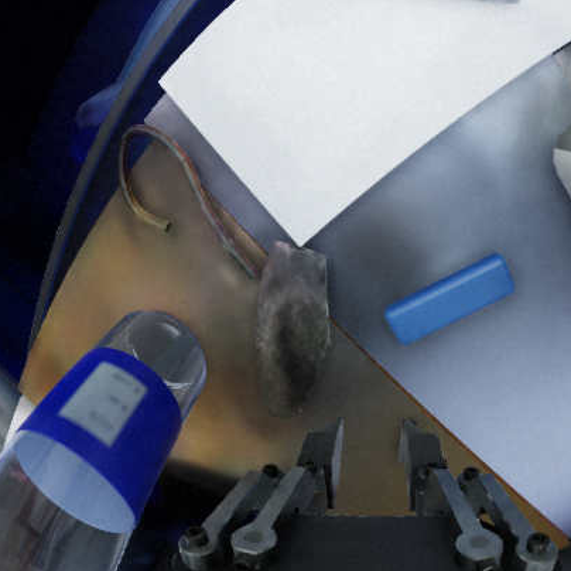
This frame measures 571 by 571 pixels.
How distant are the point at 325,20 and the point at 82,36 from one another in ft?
2.189

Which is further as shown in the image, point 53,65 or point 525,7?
point 53,65

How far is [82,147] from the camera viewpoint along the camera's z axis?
25.05 inches

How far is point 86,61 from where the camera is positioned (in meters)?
0.571

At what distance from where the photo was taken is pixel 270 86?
161mm

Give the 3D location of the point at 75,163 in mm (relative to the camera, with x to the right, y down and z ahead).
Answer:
(-412, -228, 651)

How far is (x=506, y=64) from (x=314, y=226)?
0.388 feet

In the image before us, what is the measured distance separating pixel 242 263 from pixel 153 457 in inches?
4.05

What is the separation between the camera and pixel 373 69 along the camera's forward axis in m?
0.148

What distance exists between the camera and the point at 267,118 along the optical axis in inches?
6.56

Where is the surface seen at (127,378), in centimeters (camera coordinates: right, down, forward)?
(-7.4, 4.1, 16.7)

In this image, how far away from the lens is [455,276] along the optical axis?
0.572 ft

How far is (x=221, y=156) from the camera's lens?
17.8cm

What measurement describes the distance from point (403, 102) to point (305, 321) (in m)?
0.118

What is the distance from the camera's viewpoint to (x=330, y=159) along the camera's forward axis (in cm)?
16.8

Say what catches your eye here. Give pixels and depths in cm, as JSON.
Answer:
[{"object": "clear water bottle", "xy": [50, 553], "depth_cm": 9.1}, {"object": "brown string", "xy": [122, 156], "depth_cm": 18.8}]

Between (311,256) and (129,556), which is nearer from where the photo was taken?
(311,256)

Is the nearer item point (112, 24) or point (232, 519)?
point (232, 519)
